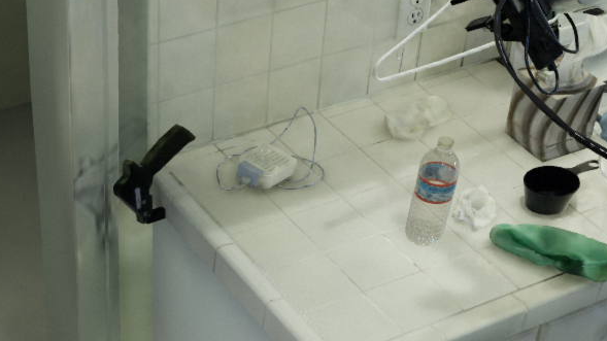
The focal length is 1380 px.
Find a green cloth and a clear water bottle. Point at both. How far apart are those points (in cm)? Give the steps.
Green cloth: at (601, 260), depth ≈ 214.7 cm
Clear water bottle: at (423, 212), depth ≈ 217.4 cm
Difference across the image ≈ 28.5 cm
Depth difference = 217.4 − 214.7 = 2.7 cm
Straight-line distance = √(difference across the image² + depth difference²) = √(28.5² + 2.7²) = 28.6 cm
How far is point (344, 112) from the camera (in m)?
2.519
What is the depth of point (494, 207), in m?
2.294
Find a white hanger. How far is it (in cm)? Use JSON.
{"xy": [456, 57], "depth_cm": 214.8}
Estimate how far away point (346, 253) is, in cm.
220.5
